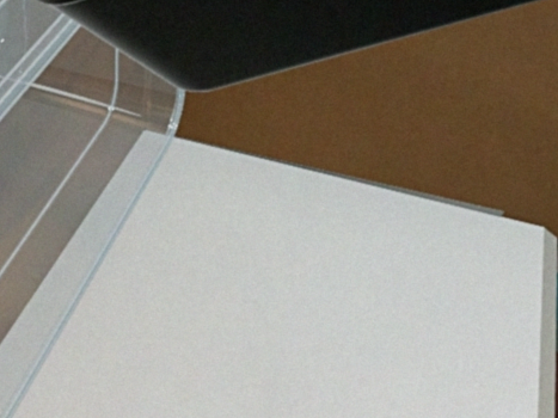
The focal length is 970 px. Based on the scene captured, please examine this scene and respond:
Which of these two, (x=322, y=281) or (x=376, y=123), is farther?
(x=376, y=123)

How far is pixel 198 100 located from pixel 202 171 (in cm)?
5.9

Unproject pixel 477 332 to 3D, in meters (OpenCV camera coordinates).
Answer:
(0.141, 0.088, 0.692)

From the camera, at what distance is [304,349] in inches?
25.99

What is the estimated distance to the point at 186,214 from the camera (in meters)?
0.755

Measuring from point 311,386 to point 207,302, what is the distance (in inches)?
3.89

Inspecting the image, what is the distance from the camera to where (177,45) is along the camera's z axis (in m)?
0.202

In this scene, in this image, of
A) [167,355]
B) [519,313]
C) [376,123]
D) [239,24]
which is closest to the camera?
[239,24]

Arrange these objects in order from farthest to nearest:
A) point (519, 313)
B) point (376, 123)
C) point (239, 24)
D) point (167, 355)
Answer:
point (376, 123)
point (519, 313)
point (167, 355)
point (239, 24)

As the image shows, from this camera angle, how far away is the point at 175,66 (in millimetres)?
209

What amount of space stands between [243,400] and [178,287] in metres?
0.109

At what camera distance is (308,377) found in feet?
2.103

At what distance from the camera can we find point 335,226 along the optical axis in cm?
76.6

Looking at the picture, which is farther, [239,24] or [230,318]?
[230,318]

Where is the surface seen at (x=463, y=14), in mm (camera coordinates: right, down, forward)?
(34, -36, 180)

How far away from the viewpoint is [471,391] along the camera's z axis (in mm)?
648

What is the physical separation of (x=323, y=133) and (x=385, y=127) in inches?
2.06

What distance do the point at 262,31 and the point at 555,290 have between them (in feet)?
1.977

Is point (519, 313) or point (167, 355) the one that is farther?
point (519, 313)

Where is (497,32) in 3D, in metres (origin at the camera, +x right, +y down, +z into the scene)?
(0.162, -0.131, 0.711)

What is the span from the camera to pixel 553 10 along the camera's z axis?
0.691m

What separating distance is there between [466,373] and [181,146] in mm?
313

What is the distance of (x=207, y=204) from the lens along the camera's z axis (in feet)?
2.517
